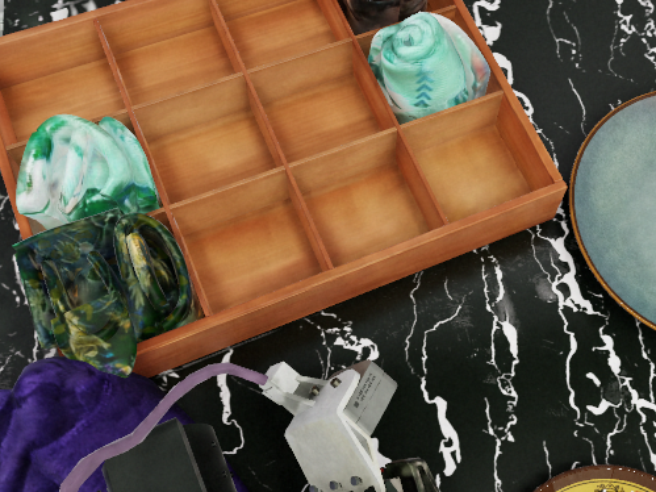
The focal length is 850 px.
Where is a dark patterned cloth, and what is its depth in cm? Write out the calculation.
Location: (93, 295)
Endpoints: (32, 321), (187, 269)
Size in pixels = sqrt((187 - 32)^2 + (321 - 269)^2) = 163 px
Physical size ≈ 9.5 cm
Distance from the camera = focal length * physical size / size in pixels = 850 * 9.5 / 163 = 49.5 cm
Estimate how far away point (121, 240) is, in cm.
52.5
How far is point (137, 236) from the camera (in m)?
0.53
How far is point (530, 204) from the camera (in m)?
0.59
